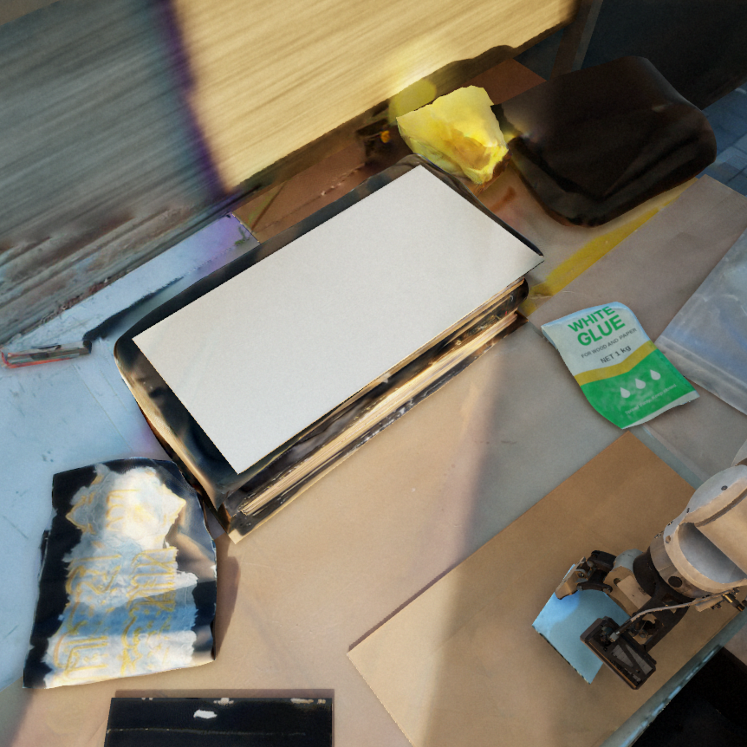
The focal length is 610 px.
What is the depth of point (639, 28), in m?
1.778
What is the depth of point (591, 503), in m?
0.883
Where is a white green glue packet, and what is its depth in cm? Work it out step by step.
Pixel: (624, 360)
Opposite edges: (574, 312), (657, 414)
Size in the image = sqrt((657 - 574)^2 + (414 - 312)^2) = 132 px
Physical size ≈ 20.9 cm
Distance from the camera = focal length * physical size / size in the image = 610 * 20.9 / 132 = 96.6 cm
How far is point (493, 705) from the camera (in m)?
0.770
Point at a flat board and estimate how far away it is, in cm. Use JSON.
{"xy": [281, 363], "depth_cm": 83.2}
